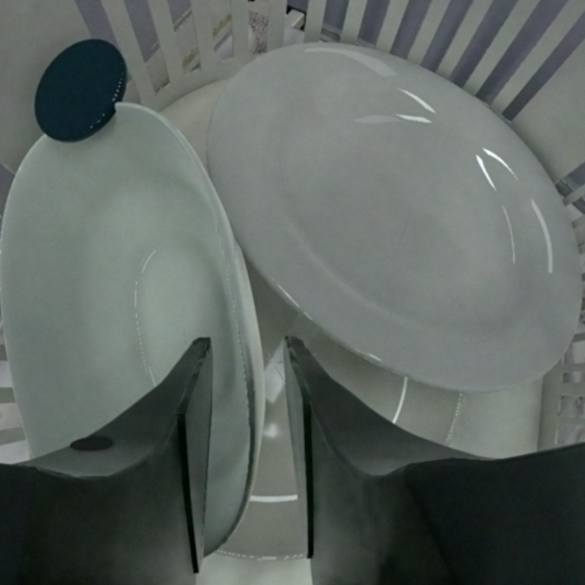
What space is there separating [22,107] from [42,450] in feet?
0.44

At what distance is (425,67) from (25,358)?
1.149 feet

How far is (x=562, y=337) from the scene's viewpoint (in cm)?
18.8

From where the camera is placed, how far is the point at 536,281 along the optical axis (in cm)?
21.0

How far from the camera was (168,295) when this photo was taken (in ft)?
0.65

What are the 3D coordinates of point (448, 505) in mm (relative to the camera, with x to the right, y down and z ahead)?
(13, 16, 30)

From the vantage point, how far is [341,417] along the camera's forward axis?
8.5 cm

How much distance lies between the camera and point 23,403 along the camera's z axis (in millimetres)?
133

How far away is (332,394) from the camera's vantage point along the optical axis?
97 mm

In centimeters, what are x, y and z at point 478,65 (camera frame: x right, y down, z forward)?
(11.3, -13.4, 22.2)

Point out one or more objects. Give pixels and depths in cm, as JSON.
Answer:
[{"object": "round white plate", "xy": [334, 231], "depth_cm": 19.3}]

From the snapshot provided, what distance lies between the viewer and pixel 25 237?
0.14 meters

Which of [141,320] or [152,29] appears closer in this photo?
[141,320]

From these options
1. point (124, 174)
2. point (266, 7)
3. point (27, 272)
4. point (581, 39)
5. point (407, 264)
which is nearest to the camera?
point (27, 272)

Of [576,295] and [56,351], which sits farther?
[576,295]

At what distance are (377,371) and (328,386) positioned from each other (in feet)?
0.39

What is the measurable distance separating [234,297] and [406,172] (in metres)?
0.14

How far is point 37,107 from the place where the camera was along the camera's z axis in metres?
0.13
